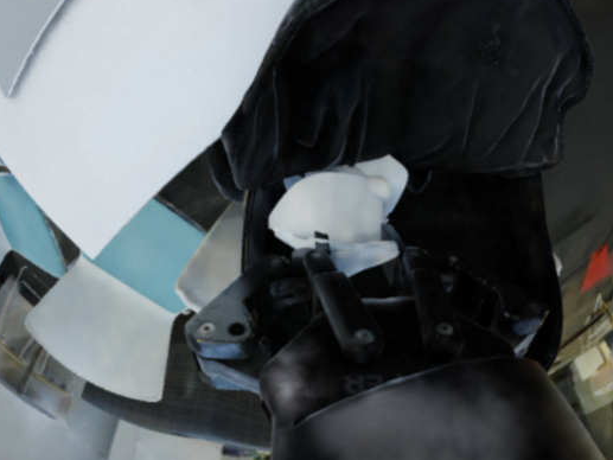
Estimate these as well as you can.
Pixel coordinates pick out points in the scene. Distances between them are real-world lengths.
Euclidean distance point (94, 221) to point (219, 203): 86.3 centimetres.
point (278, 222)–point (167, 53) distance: 15.0 centimetres.
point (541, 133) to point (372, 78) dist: 17.8 centimetres.
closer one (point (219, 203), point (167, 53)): Point (167, 53).
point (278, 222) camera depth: 18.5 centimetres.
